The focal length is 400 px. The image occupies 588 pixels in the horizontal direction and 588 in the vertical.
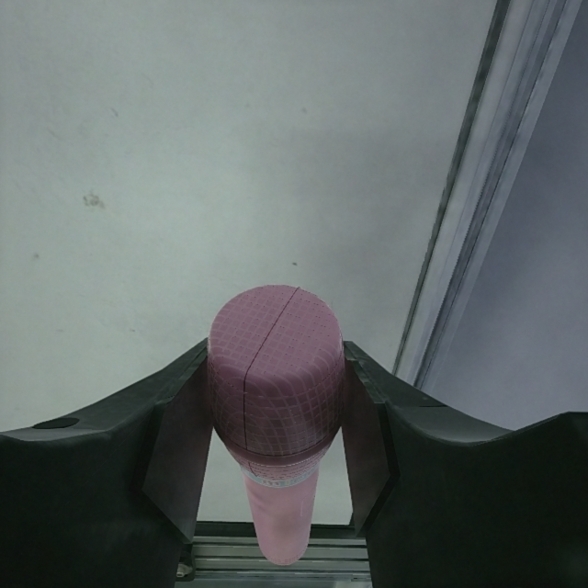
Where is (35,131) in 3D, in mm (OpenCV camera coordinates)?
(-123, -77, 190)

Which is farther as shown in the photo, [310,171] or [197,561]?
[197,561]

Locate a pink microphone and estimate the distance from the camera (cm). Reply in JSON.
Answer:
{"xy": [277, 415], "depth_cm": 10.4}

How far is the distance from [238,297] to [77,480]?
68mm

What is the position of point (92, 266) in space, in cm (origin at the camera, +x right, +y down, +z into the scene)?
(-11.6, -1.6, 23.0)

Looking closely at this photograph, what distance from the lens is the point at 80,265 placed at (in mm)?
229

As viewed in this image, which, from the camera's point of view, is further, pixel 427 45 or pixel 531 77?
pixel 531 77

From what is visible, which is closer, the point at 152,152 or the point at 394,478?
the point at 394,478

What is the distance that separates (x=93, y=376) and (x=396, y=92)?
0.844 ft

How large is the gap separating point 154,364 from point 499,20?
27.2 centimetres

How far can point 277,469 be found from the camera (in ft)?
0.407

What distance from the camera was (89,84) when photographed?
0.587 feet

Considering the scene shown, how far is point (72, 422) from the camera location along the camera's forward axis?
2.77 inches

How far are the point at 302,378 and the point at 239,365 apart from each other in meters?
0.016

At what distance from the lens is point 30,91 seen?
0.180 m

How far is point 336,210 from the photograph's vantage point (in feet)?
0.700

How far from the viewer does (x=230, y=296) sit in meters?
0.242

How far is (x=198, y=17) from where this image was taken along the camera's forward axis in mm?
166
